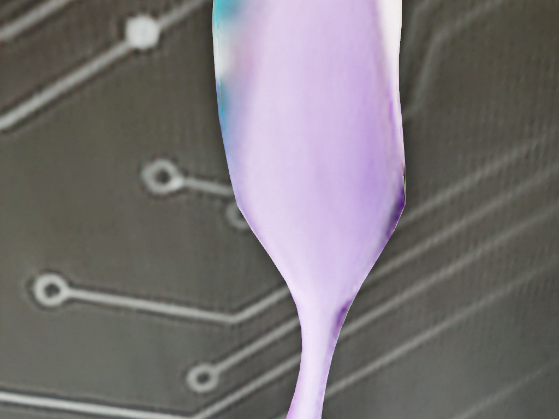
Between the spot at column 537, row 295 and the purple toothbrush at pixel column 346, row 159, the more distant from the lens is the spot at column 537, row 295.
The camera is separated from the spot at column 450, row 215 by 0.074 m.
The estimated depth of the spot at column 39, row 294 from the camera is 0.070 m.
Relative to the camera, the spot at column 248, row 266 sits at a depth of 0.073 m.
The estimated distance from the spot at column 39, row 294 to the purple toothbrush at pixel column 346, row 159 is 0.041 m.
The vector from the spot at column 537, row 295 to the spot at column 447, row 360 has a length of 0.014 m.
